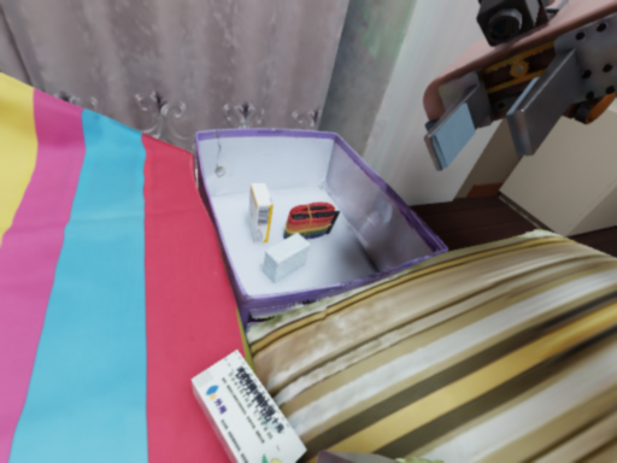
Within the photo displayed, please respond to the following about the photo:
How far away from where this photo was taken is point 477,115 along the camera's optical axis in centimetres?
19.8

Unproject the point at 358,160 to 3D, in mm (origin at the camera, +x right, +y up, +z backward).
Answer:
(79, 112, -477)

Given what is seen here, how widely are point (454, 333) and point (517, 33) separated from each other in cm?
18.0

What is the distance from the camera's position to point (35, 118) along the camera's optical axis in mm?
332

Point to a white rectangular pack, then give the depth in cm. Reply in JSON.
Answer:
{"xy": [256, 222], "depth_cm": 42.1}

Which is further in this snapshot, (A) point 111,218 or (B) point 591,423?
(A) point 111,218

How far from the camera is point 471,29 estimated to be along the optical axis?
3.049ft

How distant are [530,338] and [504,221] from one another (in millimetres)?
1543

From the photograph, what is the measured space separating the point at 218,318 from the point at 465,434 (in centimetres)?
17.9

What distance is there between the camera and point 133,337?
0.714 feet

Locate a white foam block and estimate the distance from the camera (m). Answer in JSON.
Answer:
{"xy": [295, 250], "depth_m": 0.391}

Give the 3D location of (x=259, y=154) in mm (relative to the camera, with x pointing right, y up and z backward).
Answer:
(-82, 128, -505)

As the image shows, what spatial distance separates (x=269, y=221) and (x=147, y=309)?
0.217 m

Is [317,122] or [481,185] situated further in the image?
[481,185]

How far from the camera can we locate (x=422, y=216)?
4.517 ft

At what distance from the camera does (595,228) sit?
1.472 m

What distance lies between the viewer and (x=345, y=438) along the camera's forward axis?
163 millimetres

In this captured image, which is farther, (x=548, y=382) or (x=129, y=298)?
(x=129, y=298)

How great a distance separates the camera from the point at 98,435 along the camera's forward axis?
17.3 cm
